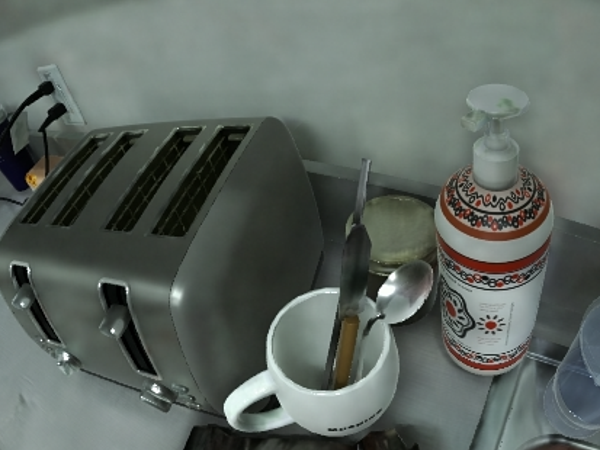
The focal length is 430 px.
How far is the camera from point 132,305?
10.70 inches

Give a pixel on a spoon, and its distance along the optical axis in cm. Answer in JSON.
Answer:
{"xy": [398, 305], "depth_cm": 28.8}

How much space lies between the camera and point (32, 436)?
373 millimetres

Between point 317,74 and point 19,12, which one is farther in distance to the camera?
point 19,12

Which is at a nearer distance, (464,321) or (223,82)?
(464,321)

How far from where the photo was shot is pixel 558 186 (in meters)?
0.329

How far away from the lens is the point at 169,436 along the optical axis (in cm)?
36.2

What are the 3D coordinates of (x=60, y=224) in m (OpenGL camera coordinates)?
(-0.219, 0.005, -0.351)

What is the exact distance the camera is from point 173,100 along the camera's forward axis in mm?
497

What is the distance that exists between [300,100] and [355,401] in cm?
28.2

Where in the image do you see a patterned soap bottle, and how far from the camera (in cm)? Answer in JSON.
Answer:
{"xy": [496, 231], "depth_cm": 24.4}

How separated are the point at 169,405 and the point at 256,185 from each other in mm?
196

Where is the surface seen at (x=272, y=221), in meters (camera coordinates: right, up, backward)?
(-0.022, 0.003, -0.349)

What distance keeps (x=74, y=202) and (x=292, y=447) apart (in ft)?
0.962

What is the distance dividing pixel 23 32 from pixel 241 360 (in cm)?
60.2

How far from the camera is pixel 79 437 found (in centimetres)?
36.9

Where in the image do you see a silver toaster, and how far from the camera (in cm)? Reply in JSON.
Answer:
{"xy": [221, 251], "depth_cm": 28.4}

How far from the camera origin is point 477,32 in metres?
0.281

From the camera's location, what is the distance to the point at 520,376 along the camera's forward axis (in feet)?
1.141
